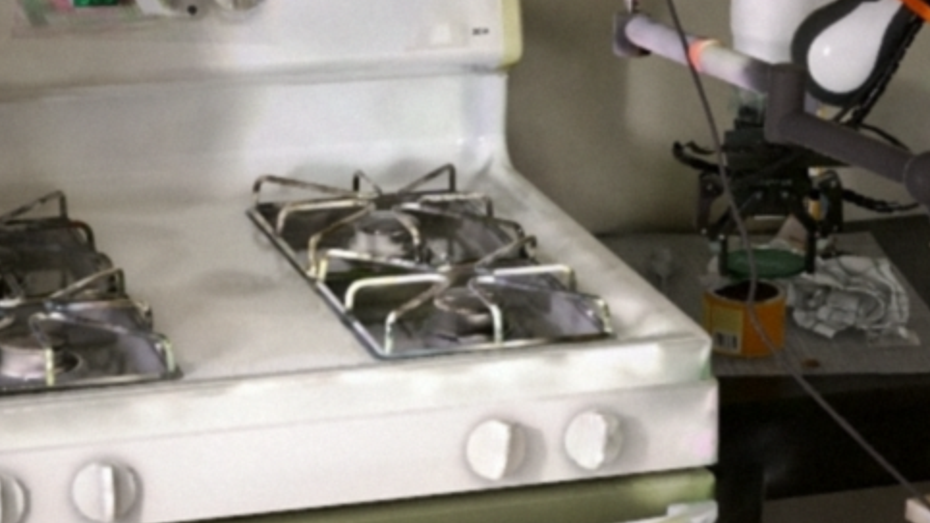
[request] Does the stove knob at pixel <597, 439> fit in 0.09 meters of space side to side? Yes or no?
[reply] yes
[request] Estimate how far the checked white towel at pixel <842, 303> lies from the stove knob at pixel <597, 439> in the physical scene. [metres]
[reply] roughly 0.67 meters
